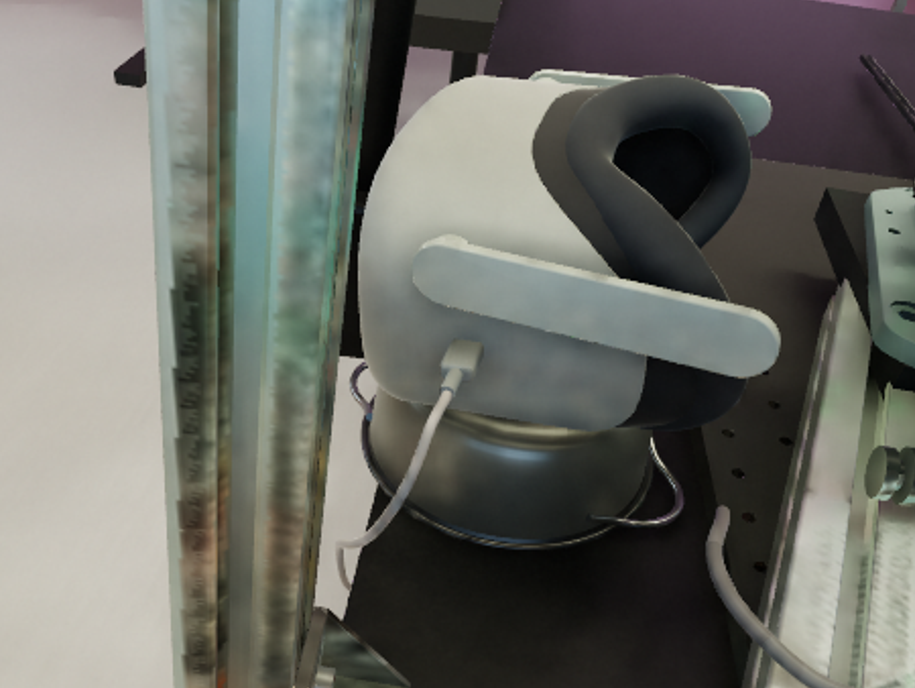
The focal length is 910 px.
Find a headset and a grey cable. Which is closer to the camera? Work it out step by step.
Headset: at (515, 202), depth ≈ 27.4 cm
Grey cable: at (816, 678), depth ≈ 23.8 cm
Compare the depths: 23.8 < 27.4
Closer: grey cable
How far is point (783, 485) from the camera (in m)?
0.370
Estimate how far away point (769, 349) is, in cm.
23.8
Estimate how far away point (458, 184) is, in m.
0.280
